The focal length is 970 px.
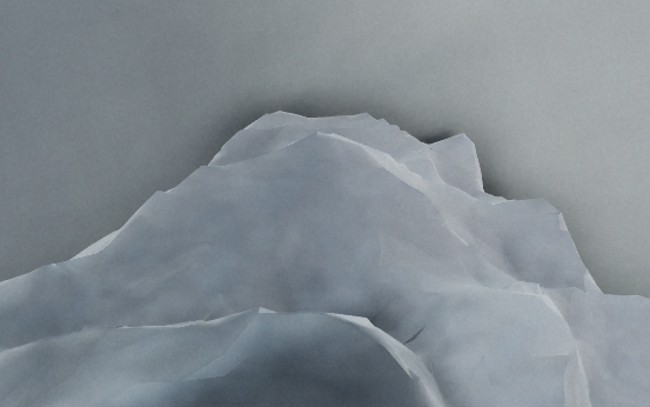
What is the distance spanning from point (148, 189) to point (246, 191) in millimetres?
63

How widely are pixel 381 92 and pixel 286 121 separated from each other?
0.02 m

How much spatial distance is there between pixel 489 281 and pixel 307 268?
0.055 feet

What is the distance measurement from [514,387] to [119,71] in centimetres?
10.2

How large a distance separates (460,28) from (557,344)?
91mm

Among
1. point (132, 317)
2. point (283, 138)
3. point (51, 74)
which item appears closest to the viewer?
point (132, 317)

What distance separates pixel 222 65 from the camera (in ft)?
0.49

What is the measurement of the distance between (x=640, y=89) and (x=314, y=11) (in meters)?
0.05

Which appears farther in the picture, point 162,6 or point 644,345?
point 162,6

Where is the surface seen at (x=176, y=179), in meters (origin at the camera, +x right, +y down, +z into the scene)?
(-0.022, -0.004, 0.147)

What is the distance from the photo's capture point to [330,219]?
0.09 metres

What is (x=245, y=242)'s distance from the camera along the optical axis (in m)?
0.08

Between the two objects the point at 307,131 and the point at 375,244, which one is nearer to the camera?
the point at 375,244

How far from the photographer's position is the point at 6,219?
0.480ft

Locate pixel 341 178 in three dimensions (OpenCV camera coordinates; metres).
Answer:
(0.002, -0.002, 0.089)

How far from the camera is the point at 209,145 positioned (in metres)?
0.15

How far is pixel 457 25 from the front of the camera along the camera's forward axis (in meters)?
0.15

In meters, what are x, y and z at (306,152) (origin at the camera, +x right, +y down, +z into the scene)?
(-0.002, -0.005, 0.091)

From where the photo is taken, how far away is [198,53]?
15.1cm

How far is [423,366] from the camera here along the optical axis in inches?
2.56

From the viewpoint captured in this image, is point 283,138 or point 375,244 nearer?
point 375,244

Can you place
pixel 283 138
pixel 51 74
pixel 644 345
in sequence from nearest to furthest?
pixel 644 345 < pixel 283 138 < pixel 51 74

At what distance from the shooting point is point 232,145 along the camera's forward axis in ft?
0.44
